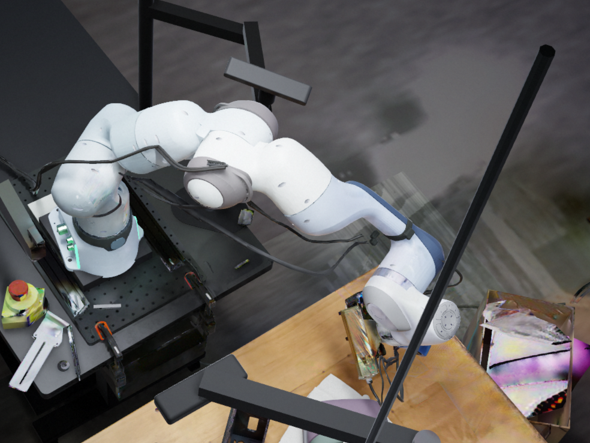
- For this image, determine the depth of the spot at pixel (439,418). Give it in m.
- 2.31 meters
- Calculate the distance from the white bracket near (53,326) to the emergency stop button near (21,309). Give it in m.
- 0.09 meters
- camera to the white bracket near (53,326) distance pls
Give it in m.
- 2.34 meters
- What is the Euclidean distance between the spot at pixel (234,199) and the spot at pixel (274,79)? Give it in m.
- 0.33 meters
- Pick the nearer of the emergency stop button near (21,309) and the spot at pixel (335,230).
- the spot at pixel (335,230)
